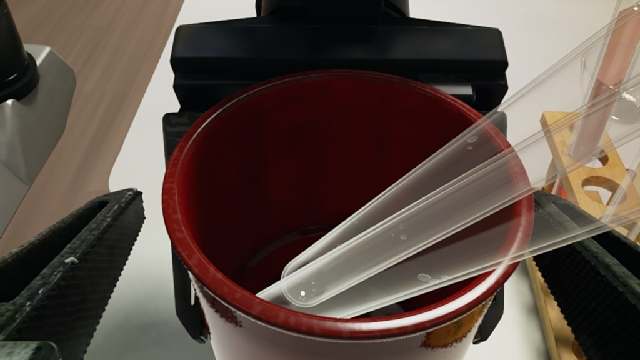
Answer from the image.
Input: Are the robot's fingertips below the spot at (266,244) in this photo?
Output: No.
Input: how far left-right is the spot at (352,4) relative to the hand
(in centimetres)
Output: That's 0.7 centimetres to the right.
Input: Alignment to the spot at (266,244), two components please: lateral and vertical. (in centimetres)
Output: Go 2.1 centimetres to the left and 3.5 centimetres down.
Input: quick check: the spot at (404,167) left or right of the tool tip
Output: Easy: right.
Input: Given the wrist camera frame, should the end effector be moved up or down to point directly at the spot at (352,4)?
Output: Nudge it up.
